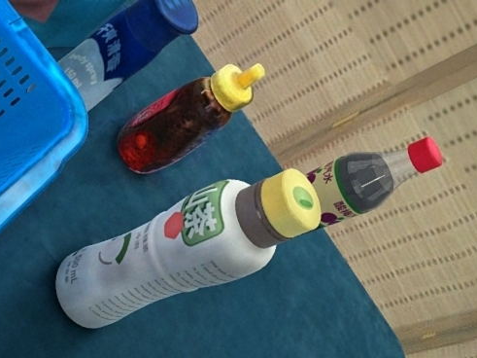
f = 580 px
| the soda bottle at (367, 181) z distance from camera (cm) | 55.8 |
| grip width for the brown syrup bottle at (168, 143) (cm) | 5.9 |
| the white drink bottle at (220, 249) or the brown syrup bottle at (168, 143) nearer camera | white drink bottle |
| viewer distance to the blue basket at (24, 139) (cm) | 42.2 |
